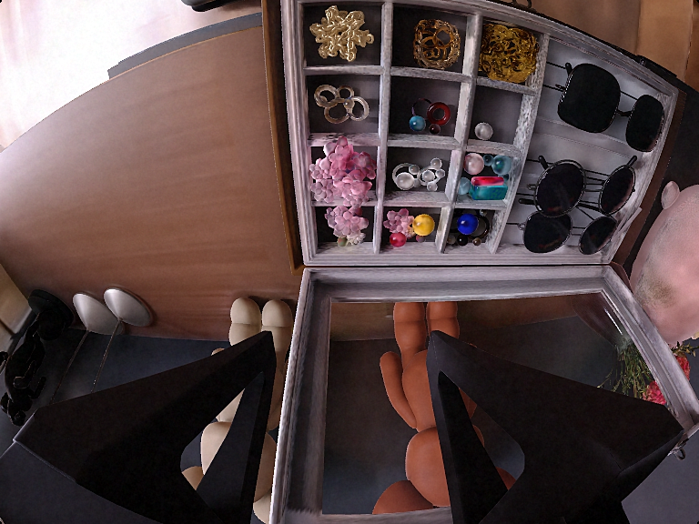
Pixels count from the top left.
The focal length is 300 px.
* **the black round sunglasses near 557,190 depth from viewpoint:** 18.7 cm
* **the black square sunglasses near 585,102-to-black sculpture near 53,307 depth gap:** 24.7 cm
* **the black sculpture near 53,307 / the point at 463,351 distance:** 70.5 cm
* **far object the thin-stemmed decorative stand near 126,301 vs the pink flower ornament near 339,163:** the thin-stemmed decorative stand
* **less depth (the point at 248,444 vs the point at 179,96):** the point at 248,444
